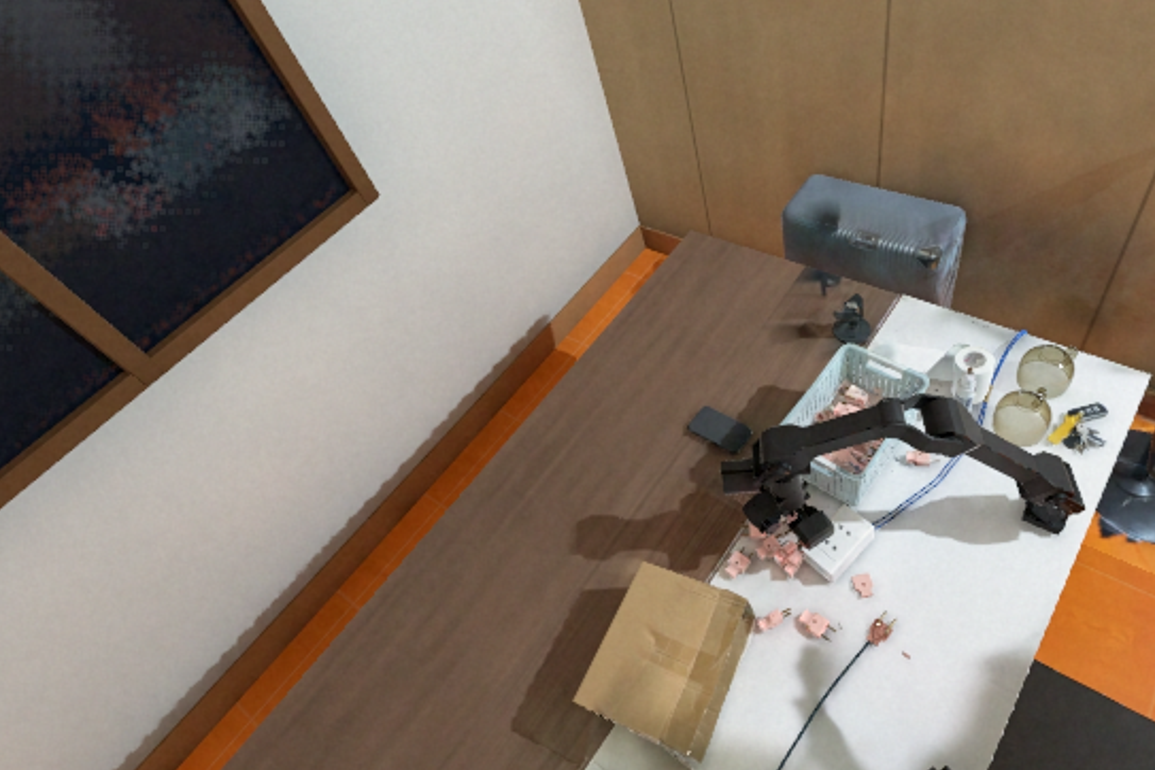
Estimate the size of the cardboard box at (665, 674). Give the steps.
Physical size ~ 25.4 cm
Edge pixels: (636, 733), (710, 585)
Apparent size = sqrt((710 - 636)**2 + (733 - 585)**2) = 165 px
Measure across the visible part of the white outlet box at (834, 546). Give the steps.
Physical size ~ 12.8 cm
Edge pixels: (814, 568), (862, 517)
Apparent size = sqrt((862 - 814)**2 + (568 - 517)**2) = 70 px
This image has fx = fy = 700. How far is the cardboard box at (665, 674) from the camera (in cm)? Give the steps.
Depth = focal length * physical size / apparent size = 700 * 25.4 / 165 = 107.8 cm
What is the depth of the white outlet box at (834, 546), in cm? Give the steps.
Depth = focal length * physical size / apparent size = 700 * 12.8 / 70 = 128.0 cm
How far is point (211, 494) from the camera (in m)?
1.793
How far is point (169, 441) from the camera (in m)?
1.659
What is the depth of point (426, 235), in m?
2.052
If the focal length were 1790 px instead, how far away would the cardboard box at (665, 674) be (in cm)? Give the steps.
Depth = focal length * physical size / apparent size = 1790 * 25.4 / 165 = 275.6 cm
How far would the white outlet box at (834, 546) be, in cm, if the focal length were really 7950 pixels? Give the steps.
Depth = focal length * physical size / apparent size = 7950 * 12.8 / 70 = 1453.7 cm
